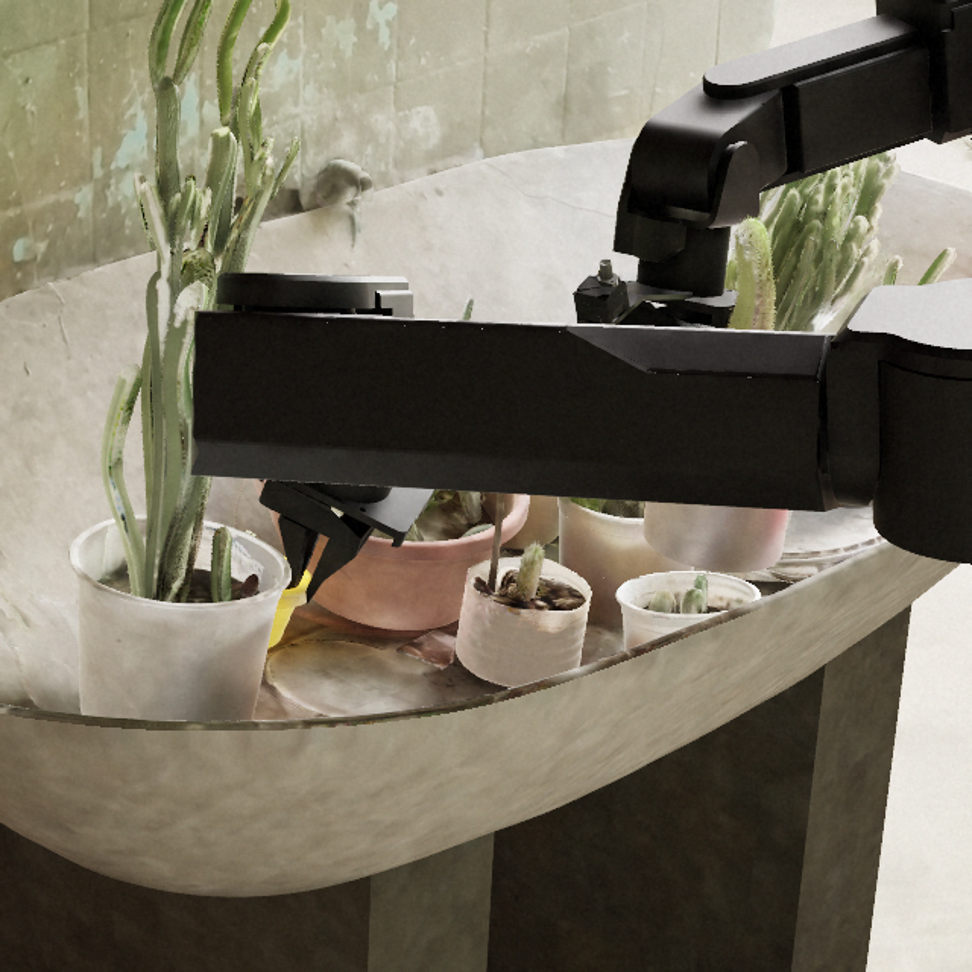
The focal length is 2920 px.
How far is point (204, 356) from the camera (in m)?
1.47
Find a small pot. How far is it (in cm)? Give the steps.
Location: (506, 640)
Edge pixels: (463, 604), (586, 624)
Span in the image = sqrt((586 - 463)^2 + (624 - 604)^2) = 125 px
Physical span: about 8.2 cm
Depth = focal length * physical span / span in the image = 2920 * 8.2 / 125 = 191.6 cm
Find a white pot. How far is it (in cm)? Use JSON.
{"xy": [134, 643], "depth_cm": 174.3}
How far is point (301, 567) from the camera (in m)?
1.90
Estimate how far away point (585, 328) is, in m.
1.41
